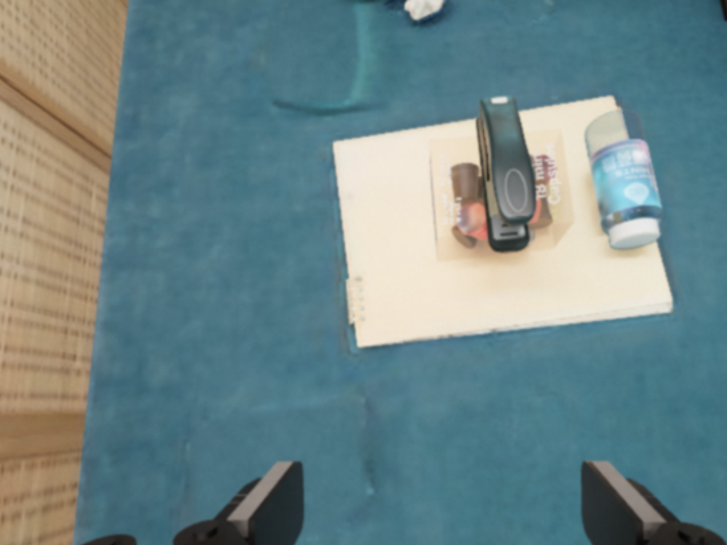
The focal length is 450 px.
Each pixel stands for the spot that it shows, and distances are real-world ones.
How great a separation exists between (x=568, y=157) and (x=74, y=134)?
2.729 ft

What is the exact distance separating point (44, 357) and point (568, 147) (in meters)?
0.79

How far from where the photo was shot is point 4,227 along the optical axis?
28.04 inches

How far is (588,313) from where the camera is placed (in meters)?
0.39

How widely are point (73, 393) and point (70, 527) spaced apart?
20.8 cm

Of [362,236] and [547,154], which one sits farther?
[362,236]

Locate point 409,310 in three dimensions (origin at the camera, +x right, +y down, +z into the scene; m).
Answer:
(0.046, 0.037, 0.418)

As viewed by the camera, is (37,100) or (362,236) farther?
(37,100)

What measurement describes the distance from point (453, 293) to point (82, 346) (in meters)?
0.69

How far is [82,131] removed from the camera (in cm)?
88.9

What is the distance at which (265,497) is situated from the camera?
0.374ft

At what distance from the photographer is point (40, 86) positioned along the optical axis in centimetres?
81.9

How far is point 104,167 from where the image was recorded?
93.0 centimetres

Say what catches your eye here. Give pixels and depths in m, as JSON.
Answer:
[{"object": "clear plastic bottle", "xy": [626, 151], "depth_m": 0.375}, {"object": "clear box", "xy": [455, 163], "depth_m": 0.380}, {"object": "black stapler", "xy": [511, 202], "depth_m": 0.308}]

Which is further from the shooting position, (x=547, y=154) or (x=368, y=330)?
(x=368, y=330)

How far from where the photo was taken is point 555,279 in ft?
1.32

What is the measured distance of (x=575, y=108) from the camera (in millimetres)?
449

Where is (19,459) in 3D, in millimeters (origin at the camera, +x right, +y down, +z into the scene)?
(-473, 264, 680)
